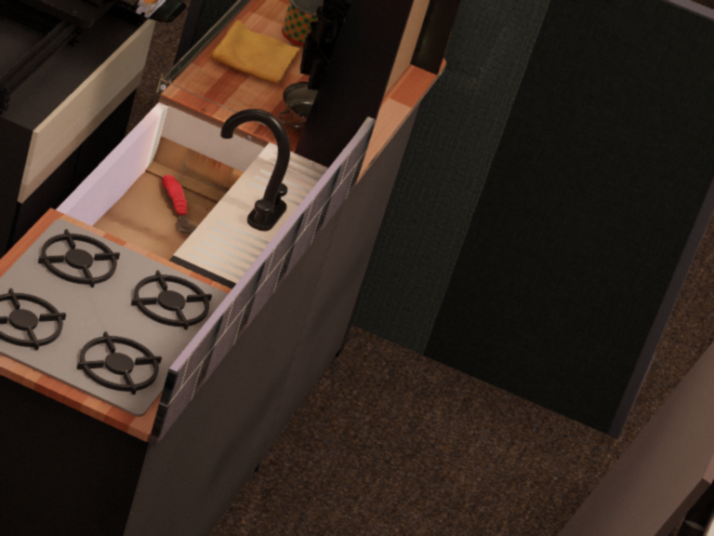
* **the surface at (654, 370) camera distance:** 4.22 metres
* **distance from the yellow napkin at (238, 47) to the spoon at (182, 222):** 0.31 metres
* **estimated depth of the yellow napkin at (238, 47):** 3.62 metres
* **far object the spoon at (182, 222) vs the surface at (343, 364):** the surface at (343, 364)
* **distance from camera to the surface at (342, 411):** 3.92 metres
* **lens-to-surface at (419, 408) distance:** 3.98 metres
